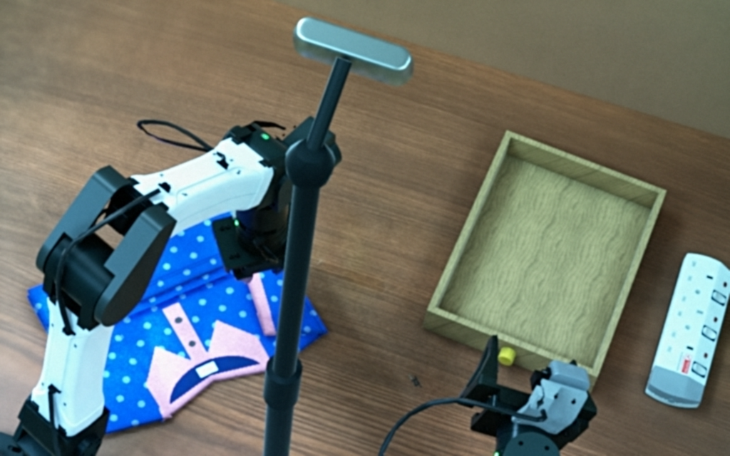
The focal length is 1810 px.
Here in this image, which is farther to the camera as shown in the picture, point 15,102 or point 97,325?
point 15,102

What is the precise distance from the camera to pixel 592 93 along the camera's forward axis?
7.899 ft

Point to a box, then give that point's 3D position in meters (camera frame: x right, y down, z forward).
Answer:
[567,272], at (0.253, 0.056, 2.256)

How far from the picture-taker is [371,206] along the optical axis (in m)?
2.29

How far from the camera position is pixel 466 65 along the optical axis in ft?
7.95

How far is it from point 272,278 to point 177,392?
19.1 cm

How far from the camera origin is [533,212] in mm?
2300

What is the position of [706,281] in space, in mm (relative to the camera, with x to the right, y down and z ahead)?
(423, 67, 2243)

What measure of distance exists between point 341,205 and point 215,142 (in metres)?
0.18

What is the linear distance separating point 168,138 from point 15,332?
33.5 centimetres

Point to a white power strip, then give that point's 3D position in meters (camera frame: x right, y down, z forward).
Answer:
(708,278), at (0.428, 0.063, 2.248)

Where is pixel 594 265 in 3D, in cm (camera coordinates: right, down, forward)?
(28.8, 4.7, 226.6)

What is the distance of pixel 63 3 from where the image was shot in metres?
2.41

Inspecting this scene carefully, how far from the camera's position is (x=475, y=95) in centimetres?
239.7

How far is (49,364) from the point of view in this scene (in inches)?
72.23

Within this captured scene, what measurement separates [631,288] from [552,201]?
154mm

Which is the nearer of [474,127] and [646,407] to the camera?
[646,407]

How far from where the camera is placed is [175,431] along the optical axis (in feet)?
6.86

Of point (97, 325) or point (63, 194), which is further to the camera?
point (63, 194)
